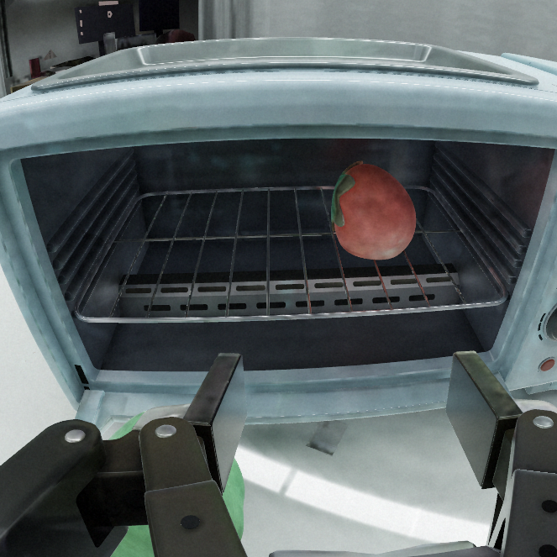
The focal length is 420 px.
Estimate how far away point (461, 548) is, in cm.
4.8
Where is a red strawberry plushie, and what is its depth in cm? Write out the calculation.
Position in the image: (368, 222)
Edge pixels: (332, 194), (413, 234)
Size in pixels = sqrt((413 - 332)^2 + (234 - 194)^2) = 90 px
Actual size ≈ 5.1 cm
Depth = focal length * actual size / size in pixels = 420 * 5.1 / 90 = 23.8 cm
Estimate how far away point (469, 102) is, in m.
0.137
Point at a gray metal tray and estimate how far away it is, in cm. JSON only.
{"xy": [208, 53], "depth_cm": 25.5}
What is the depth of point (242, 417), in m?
0.112
